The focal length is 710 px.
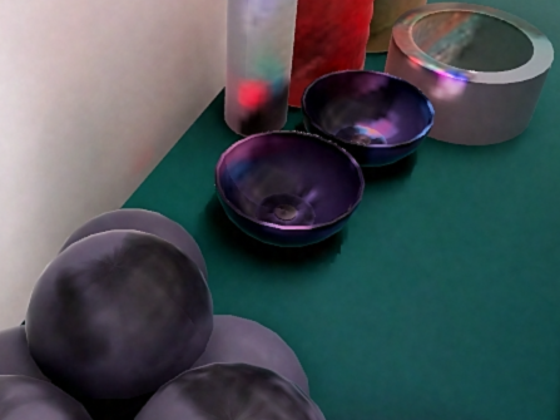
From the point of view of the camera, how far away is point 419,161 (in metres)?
0.44

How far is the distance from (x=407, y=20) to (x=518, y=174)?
0.12 metres

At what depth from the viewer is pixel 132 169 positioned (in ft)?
1.50

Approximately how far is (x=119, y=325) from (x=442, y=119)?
0.856 ft

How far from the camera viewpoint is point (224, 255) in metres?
0.37

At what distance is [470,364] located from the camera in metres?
0.34

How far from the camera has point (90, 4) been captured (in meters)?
0.35

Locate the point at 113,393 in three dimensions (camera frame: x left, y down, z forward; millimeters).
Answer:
(63, 69, 269)

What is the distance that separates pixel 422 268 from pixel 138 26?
20.9 centimetres

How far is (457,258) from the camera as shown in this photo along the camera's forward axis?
38.2 centimetres

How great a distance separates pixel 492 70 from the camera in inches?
19.81

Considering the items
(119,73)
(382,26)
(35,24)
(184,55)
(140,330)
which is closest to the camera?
(140,330)

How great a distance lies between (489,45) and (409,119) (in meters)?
0.10

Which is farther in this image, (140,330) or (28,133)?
(28,133)

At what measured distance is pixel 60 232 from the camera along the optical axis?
0.40m

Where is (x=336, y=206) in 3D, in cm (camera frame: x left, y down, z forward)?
(-3.0, -0.2, 38.9)

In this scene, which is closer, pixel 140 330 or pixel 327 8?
pixel 140 330
